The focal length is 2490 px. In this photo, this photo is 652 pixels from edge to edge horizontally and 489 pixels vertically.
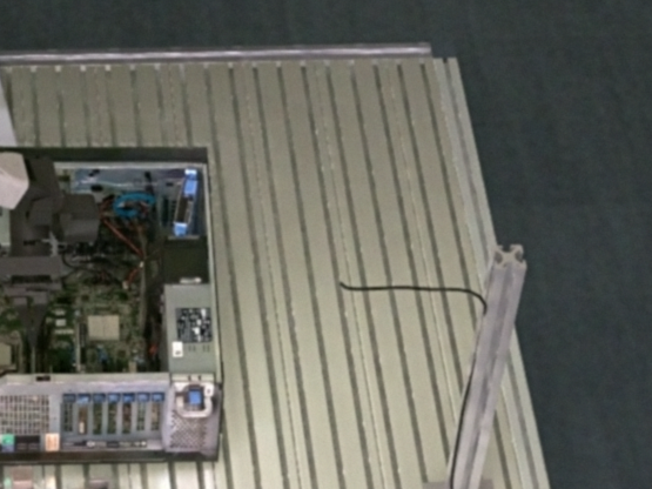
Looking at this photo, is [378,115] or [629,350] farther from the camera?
[629,350]

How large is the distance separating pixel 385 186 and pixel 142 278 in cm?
50.2

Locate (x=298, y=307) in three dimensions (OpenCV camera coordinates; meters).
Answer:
(-0.041, 0.095, 3.764)

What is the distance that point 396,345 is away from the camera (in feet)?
12.239

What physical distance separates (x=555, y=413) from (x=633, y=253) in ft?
1.513

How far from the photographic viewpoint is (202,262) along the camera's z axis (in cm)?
357.9

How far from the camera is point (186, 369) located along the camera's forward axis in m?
3.448

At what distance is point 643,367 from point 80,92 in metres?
1.378

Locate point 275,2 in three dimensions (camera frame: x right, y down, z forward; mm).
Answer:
(-110, -525, 5429)

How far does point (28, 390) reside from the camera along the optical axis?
3.416 meters

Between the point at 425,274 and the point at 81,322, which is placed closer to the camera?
the point at 81,322

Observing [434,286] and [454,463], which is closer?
[454,463]

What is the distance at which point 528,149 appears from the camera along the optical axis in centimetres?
519.6

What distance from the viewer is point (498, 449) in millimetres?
3630

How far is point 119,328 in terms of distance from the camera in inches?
144.65

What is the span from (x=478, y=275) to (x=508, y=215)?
4.069ft

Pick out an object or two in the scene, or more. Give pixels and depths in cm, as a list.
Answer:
- blue computer component [189, 210]: 364.9 cm

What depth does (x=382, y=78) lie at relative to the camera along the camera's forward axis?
4109 millimetres
